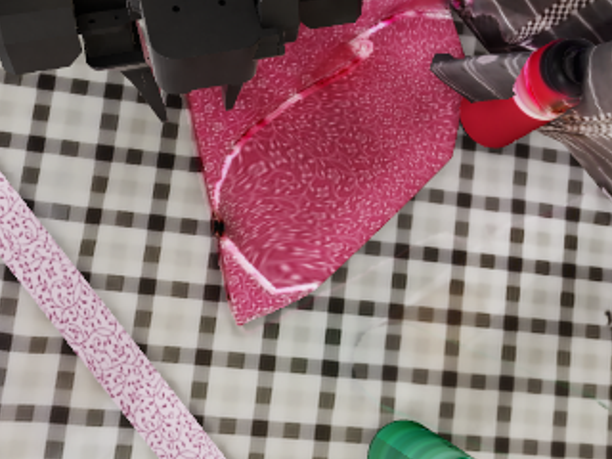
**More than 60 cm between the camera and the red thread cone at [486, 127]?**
No

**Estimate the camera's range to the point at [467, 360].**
It's about 45.7 cm away.

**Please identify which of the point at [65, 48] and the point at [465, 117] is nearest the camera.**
Pretty sure it's the point at [65, 48].

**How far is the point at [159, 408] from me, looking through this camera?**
Roughly 41.4 cm from the viewpoint.

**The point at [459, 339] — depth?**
Estimated at 45.8 cm.

